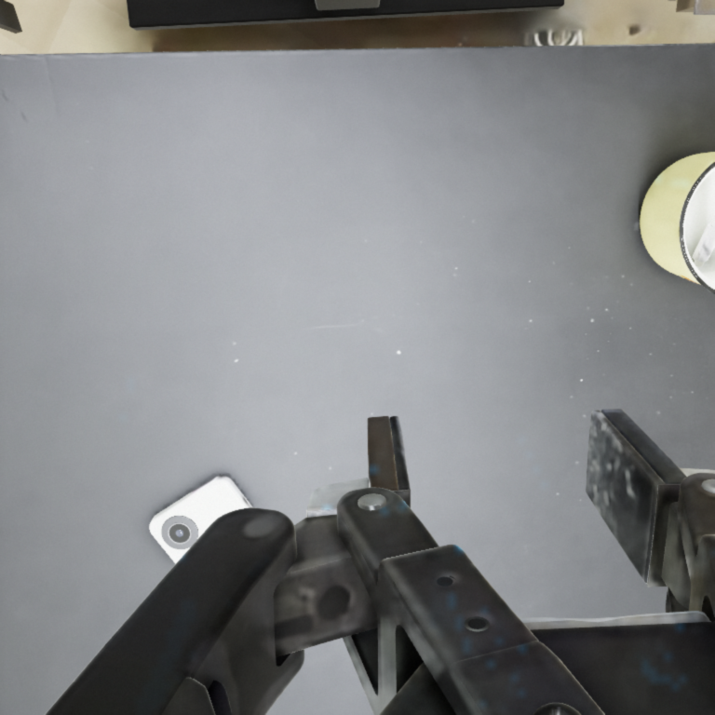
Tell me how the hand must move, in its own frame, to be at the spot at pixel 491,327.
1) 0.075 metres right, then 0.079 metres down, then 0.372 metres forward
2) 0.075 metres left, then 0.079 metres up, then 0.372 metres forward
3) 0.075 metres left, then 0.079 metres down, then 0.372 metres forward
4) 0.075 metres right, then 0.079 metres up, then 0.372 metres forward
1
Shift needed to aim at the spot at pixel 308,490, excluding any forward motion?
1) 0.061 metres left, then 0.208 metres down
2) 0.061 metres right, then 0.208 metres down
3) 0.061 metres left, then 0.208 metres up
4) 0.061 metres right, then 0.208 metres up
1
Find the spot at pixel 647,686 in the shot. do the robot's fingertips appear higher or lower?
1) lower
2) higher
2
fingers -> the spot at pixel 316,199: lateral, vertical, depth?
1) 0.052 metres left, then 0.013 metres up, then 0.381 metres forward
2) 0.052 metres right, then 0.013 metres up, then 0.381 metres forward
1
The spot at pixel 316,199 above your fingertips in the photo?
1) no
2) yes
2
